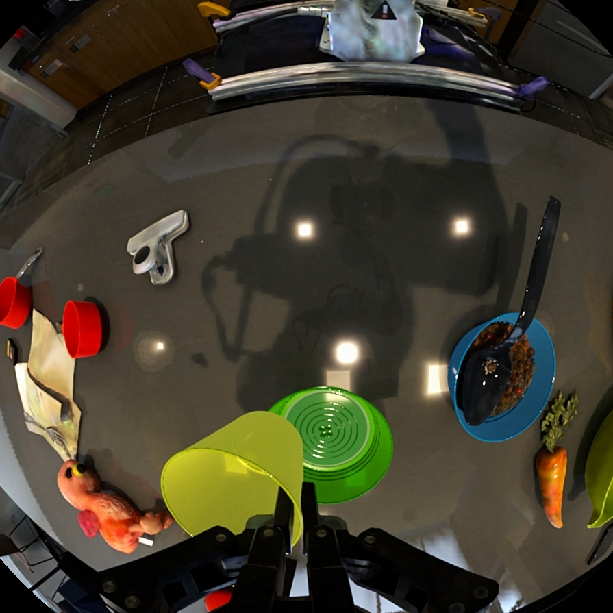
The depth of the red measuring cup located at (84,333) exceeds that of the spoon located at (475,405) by 3.3 centimeters.
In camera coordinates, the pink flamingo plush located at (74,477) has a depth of 25.0 centimeters.
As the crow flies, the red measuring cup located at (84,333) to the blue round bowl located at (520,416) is 48.3 centimeters.
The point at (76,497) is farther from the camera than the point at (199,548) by 17.1 centimeters.
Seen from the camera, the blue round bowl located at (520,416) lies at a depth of 19.8 centimeters.
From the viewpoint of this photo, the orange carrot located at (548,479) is 18.4 centimeters away.
